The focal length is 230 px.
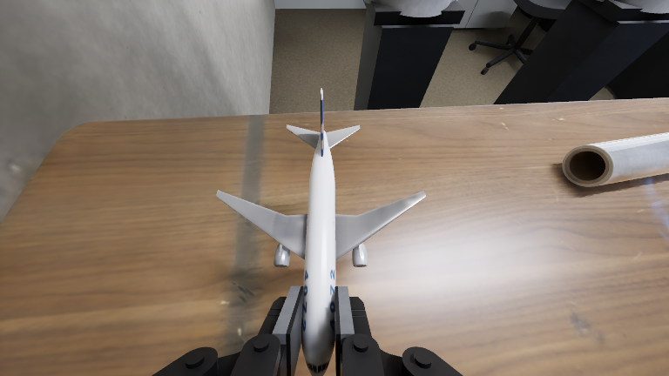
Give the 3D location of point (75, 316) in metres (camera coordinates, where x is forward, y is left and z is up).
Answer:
(0.174, 0.197, -0.098)

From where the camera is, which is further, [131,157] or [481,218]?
[131,157]

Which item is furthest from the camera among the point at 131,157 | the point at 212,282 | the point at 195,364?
the point at 131,157

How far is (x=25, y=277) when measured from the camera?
0.614ft

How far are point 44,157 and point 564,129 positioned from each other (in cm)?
61.7

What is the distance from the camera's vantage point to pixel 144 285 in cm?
18.7

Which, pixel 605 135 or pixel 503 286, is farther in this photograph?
pixel 605 135

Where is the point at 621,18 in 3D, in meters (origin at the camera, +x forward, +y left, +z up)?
(0.471, -0.590, 0.348)

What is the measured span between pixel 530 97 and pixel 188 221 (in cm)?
89.6

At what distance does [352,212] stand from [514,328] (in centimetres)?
15.8

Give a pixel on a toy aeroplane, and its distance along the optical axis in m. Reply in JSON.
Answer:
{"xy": [297, 231], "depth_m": 0.134}

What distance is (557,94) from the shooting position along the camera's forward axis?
0.616 meters

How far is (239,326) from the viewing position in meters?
0.175

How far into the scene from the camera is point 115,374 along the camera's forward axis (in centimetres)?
15.8

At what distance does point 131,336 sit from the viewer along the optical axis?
16.9 centimetres

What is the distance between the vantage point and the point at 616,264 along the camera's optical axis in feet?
0.687

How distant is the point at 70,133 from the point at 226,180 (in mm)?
203

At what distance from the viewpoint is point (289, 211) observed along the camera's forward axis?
0.740 ft
